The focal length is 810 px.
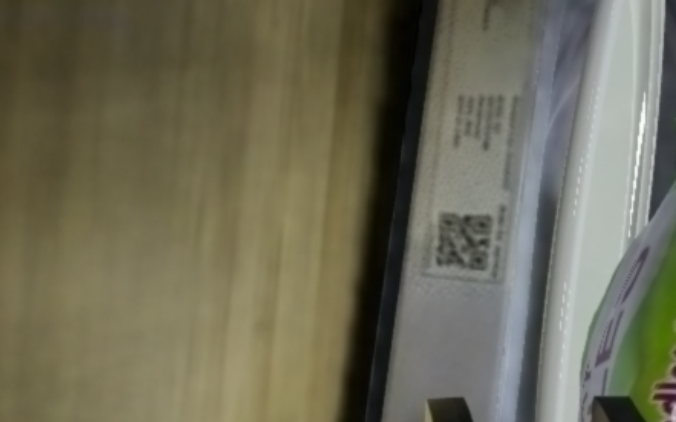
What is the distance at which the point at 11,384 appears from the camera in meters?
0.142

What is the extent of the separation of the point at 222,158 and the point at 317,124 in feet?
0.137

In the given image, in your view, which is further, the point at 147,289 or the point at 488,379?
the point at 488,379

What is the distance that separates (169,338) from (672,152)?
0.332m

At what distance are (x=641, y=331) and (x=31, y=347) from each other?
147 mm

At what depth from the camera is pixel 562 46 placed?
279 millimetres

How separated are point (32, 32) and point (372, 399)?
0.135 metres

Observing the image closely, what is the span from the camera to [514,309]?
21.0cm

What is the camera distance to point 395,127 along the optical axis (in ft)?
0.865

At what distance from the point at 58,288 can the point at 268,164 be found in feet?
0.227

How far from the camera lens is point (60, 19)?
0.488 feet

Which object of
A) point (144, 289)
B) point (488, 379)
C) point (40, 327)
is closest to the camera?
point (40, 327)

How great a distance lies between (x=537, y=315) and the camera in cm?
29.3

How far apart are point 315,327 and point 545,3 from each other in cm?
10.9

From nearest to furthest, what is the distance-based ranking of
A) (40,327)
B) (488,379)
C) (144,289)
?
(40,327)
(144,289)
(488,379)

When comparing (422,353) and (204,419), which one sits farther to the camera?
(422,353)

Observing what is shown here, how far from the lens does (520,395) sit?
28.1cm

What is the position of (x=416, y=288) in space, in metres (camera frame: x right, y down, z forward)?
(0.022, 0.022, 0.223)

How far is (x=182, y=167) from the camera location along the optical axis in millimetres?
178

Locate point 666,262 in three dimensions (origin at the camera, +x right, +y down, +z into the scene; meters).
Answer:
(0.087, 0.014, 0.211)

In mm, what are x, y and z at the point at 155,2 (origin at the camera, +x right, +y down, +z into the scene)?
(-37, -42, 169)

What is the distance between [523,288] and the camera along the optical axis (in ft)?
0.710
